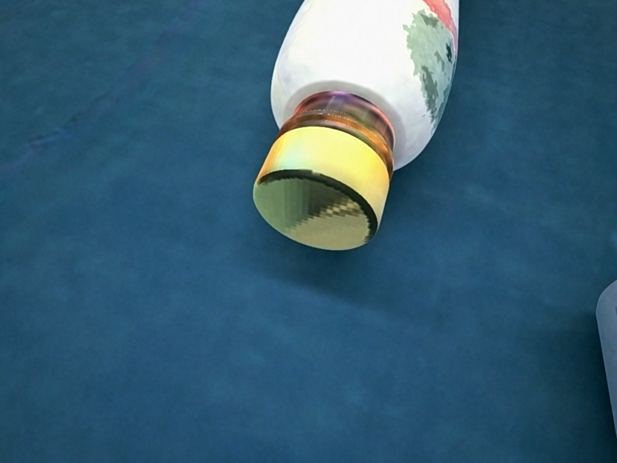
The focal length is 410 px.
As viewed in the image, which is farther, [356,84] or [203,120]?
[203,120]

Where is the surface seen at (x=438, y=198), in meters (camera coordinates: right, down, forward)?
(0.054, -0.014, 0.168)

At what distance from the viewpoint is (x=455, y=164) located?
0.178 m

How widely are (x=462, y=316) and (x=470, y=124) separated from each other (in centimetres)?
9.6

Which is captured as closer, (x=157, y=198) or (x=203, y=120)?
(x=157, y=198)

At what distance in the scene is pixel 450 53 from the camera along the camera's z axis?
137 millimetres

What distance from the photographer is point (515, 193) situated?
6.71 inches

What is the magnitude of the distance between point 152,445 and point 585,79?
0.251 metres

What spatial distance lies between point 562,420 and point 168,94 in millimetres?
202

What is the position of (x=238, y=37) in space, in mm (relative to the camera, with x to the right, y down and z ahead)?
(-38, -104, 219)

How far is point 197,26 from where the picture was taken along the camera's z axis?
0.223 metres

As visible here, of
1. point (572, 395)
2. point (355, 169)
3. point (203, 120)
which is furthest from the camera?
point (203, 120)

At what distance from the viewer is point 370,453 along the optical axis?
0.119 metres

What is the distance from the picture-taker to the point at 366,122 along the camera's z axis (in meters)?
0.120

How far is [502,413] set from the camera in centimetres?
12.6

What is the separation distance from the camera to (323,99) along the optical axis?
0.124 meters

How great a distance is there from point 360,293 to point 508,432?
61 millimetres

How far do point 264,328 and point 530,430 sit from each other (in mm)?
87

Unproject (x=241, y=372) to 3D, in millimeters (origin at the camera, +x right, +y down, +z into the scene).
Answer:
(-21, 45, 130)

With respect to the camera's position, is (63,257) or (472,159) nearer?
(63,257)

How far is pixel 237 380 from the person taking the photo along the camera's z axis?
0.422 feet

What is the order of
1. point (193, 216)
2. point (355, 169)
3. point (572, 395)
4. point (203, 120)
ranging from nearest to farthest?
point (355, 169) → point (572, 395) → point (193, 216) → point (203, 120)

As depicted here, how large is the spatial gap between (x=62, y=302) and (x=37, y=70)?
0.129m
